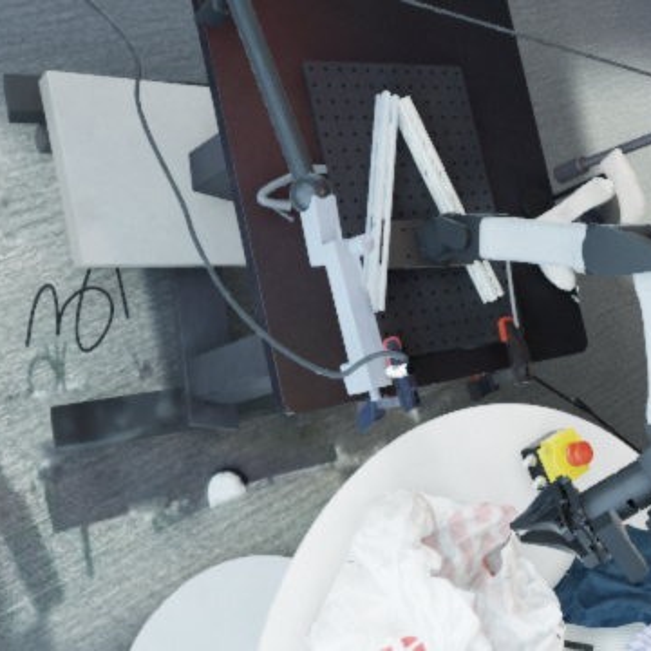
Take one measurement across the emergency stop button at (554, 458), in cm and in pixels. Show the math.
Physical span ≈ 10.6 cm
Opposite edges: (528, 471), (589, 443)
Span in pixels = √((589 - 528)² + (471 - 443)²) = 67 px
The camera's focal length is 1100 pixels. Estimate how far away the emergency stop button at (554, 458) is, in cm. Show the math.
Distance = focal length × physical span / span in pixels = 1100 × 10.6 / 67 = 174.0 cm
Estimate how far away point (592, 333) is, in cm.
310.1
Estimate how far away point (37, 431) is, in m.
2.081
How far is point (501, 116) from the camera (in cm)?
183.5
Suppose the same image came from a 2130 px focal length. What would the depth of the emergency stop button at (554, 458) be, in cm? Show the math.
Distance = focal length × physical span / span in pixels = 2130 × 10.6 / 67 = 337.0 cm
